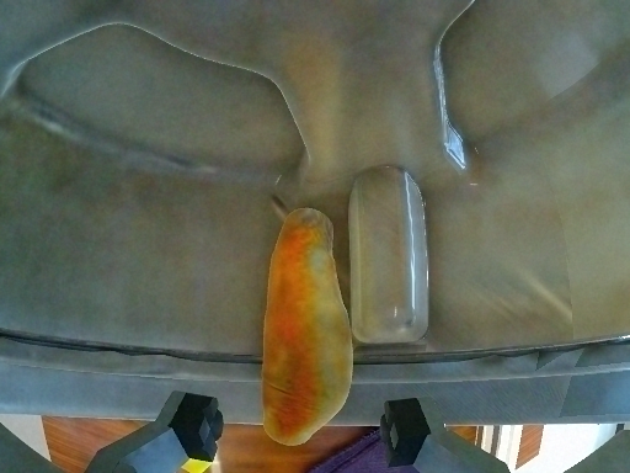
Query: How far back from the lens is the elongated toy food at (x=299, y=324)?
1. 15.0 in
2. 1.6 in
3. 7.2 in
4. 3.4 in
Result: 4
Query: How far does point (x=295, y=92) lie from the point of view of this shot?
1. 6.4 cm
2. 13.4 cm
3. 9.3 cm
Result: 1
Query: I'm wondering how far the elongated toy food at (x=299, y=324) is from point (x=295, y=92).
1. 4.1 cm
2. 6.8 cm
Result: 2
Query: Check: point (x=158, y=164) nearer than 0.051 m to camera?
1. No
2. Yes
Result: 1
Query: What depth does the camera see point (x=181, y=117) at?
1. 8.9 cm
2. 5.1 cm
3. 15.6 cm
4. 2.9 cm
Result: 1
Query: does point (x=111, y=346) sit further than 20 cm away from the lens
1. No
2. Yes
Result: 1
